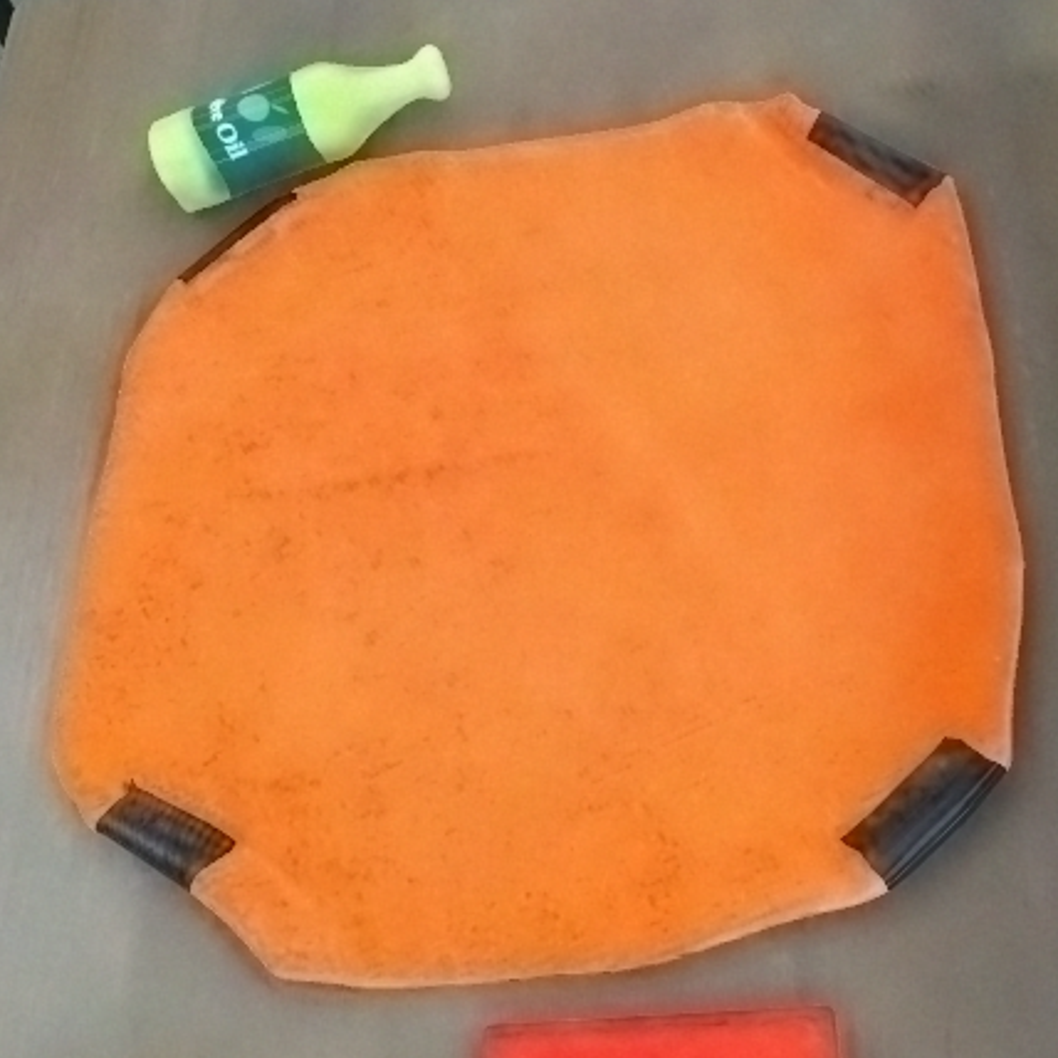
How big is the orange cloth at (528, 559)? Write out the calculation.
Actual size ≈ 28.1 cm
Edges: (71, 634), (1007, 481)
Size in pixels = √((1007 - 71)² + (634 - 481)²) = 948 px
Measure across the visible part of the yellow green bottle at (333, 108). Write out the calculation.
Actual size ≈ 10.4 cm
Edges: (158, 171), (447, 69)
Size in pixels = √((447 - 158)² + (171 - 69)²) = 306 px
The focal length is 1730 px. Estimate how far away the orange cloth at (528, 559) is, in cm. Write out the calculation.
Depth = focal length · actual size / size in pixels = 1730 · 28.1 / 948 = 51.3 cm
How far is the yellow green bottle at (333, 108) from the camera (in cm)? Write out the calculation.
Depth = focal length · actual size / size in pixels = 1730 · 10.4 / 306 = 58.8 cm
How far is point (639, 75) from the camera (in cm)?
59.9
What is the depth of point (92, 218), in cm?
62.4
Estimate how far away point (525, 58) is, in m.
0.61
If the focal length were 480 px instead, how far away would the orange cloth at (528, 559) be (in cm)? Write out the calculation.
Depth = focal length · actual size / size in pixels = 480 · 28.1 / 948 = 14.2 cm
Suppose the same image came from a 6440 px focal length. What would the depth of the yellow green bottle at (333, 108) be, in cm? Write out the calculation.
Depth = focal length · actual size / size in pixels = 6440 · 10.4 / 306 = 218.9 cm
